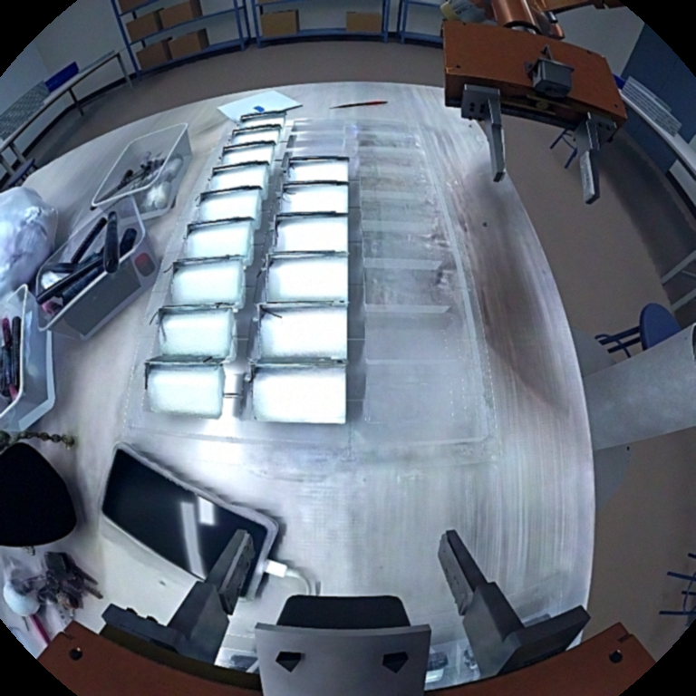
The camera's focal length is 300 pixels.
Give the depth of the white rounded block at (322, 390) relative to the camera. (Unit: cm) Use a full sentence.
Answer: Judging by eye, the white rounded block at (322, 390) is 21.2 cm from the camera.
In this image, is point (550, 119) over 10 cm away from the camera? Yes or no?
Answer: Yes
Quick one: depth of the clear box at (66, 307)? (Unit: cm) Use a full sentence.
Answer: Relative to the camera, the clear box at (66, 307) sits at a depth of 19.9 cm.
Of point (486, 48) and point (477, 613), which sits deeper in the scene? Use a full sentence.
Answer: Of point (486, 48) and point (477, 613), the more remote from the camera is point (486, 48).
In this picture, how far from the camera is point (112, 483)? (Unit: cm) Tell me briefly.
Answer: The depth at point (112, 483) is 19.0 cm.
